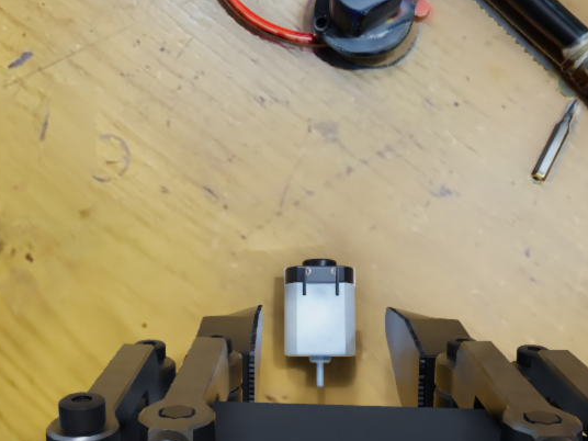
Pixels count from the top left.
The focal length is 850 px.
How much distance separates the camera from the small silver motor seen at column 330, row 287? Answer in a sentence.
Along the camera's viewing axis, the small silver motor seen at column 330, row 287 is 23.9 centimeters out.

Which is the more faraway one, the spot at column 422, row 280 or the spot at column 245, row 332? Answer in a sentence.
Between the spot at column 422, row 280 and the spot at column 245, row 332, the greater distance from the camera belongs to the spot at column 422, row 280.

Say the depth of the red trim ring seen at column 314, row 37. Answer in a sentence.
The z-distance from the camera to the red trim ring seen at column 314, row 37 is 26.2 centimeters.

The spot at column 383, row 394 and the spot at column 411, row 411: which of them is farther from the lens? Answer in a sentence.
Measured from the camera, the farther of the spot at column 383, row 394 and the spot at column 411, row 411 is the spot at column 383, row 394.

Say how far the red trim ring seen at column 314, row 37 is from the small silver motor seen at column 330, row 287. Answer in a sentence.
A straight line from the red trim ring seen at column 314, row 37 to the small silver motor seen at column 330, row 287 would be 7.9 centimeters long.

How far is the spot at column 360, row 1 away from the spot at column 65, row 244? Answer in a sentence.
The 3D distance between the spot at column 360, row 1 and the spot at column 65, row 244 comes to 11.3 centimeters.

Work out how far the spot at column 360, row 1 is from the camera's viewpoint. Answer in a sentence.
The range from the camera to the spot at column 360, row 1 is 24.4 centimeters.

